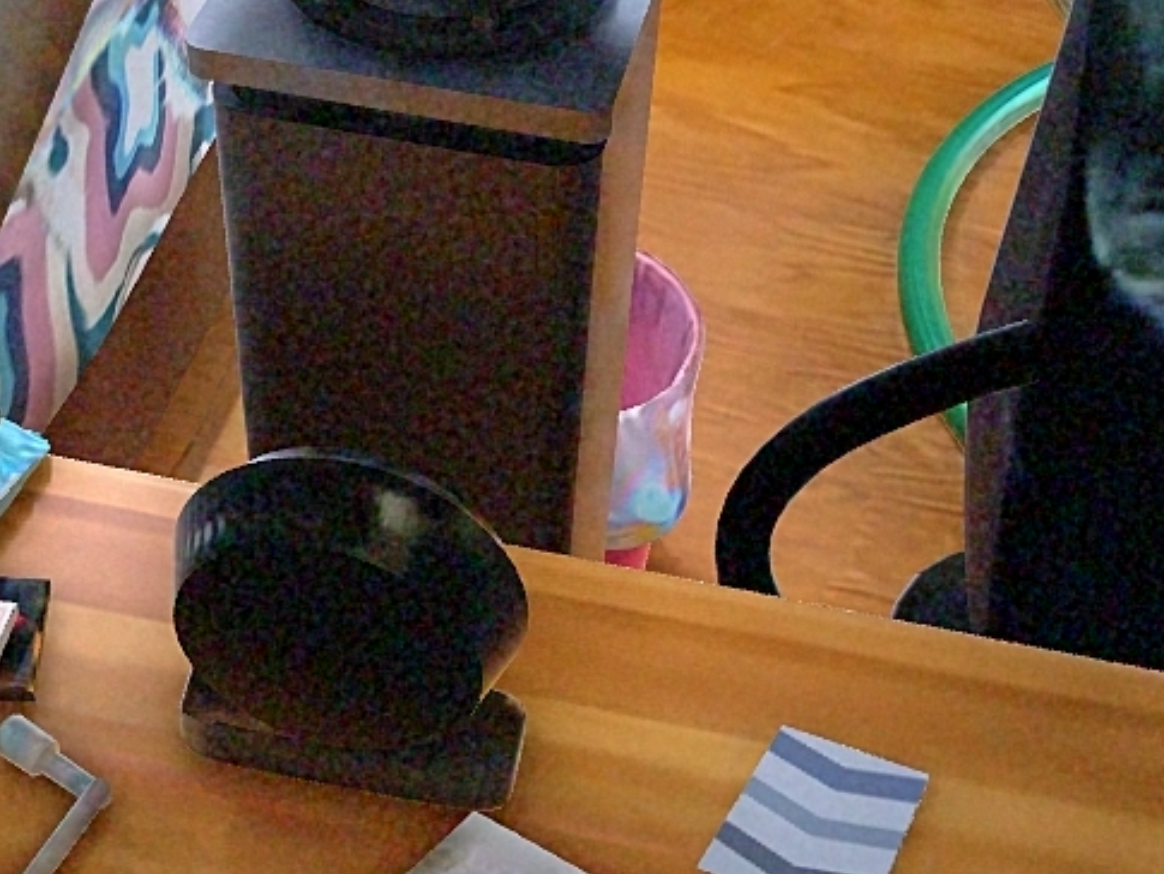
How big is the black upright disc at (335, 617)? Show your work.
Real size ≈ 10.5 cm
Edge pixels: (173, 590), (519, 648)
Size in the image = √((519 − 173)² + (648 − 590)²) = 351 px
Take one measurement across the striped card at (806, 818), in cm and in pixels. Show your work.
Real size ≈ 5.4 cm
Edge pixels: (741, 790), (896, 857)
Size in the image = √((896 − 741)² + (857 − 790)²) = 169 px
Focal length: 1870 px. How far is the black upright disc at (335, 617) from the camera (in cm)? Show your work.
Distance = focal length × real size ÷ size in the image = 1870 × 10.5 ÷ 351 = 55.9 cm
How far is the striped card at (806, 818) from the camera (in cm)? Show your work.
Distance = focal length × real size ÷ size in the image = 1870 × 5.4 ÷ 169 = 59.8 cm
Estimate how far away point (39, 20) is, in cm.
39.3
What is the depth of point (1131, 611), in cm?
96.7
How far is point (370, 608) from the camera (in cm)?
53.8
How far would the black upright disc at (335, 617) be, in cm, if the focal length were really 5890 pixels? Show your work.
Distance = focal length × real size ÷ size in the image = 5890 × 10.5 ÷ 351 = 176.2 cm
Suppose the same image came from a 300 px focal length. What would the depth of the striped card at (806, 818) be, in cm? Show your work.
Distance = focal length × real size ÷ size in the image = 300 × 5.4 ÷ 169 = 9.6 cm
